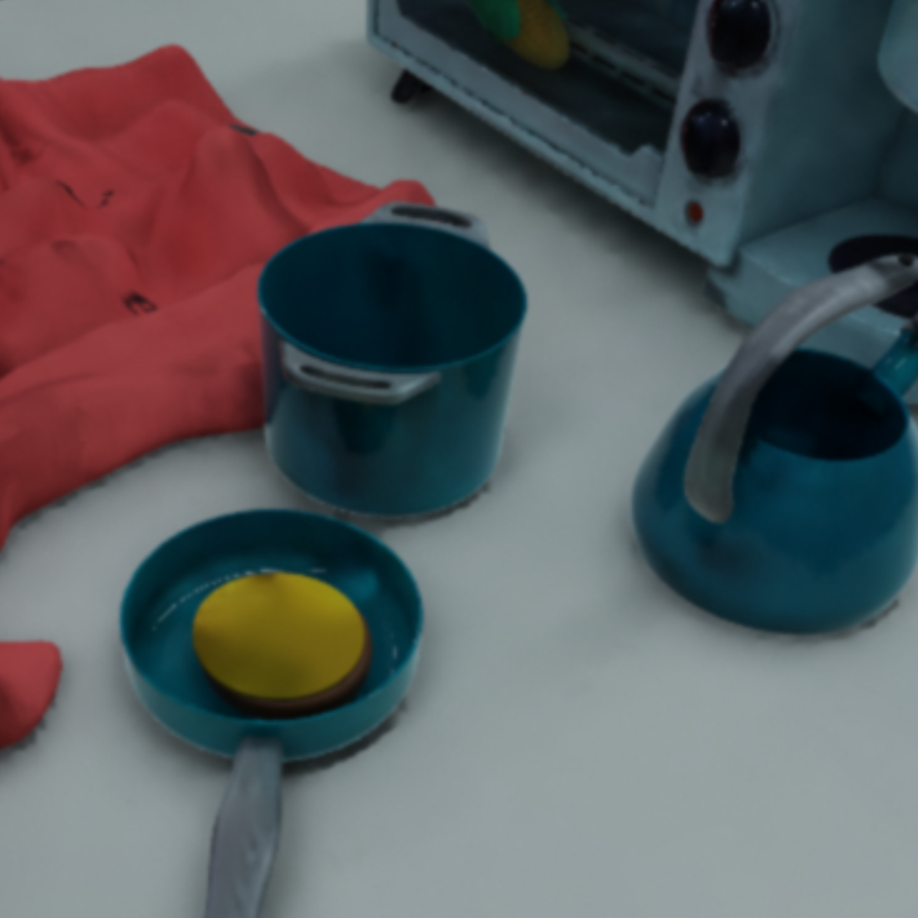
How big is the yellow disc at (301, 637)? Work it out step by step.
Actual size ~ 6.4 cm
Opposite edges: (193, 637), (363, 637)
Size in the image = 363 - 193 = 170 px
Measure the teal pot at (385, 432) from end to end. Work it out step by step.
Actual size ~ 10.6 cm
Opposite edges: (261, 358), (518, 358)
Size in the image = 518 - 261 = 257 px
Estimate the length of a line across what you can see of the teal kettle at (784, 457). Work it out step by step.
Actual size ~ 13.6 cm
Opposite edges: (761, 629), (808, 283)
Size in the image = sqrt((808 - 761)**2 + (629 - 283)**2) = 349 px
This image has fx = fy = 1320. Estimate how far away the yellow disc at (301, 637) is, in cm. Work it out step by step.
Depth = focal length * actual size / size in the image = 1320 * 6.4 / 170 = 49.7 cm
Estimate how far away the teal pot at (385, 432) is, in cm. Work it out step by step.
Depth = focal length * actual size / size in the image = 1320 * 10.6 / 257 = 54.4 cm
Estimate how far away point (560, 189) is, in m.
0.788
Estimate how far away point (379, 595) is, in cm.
53.7
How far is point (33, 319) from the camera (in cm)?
63.3
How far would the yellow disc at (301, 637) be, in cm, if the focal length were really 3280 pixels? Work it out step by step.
Depth = focal length * actual size / size in the image = 3280 * 6.4 / 170 = 123.5 cm
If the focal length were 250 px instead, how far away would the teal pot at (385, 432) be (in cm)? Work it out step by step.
Depth = focal length * actual size / size in the image = 250 * 10.6 / 257 = 10.3 cm
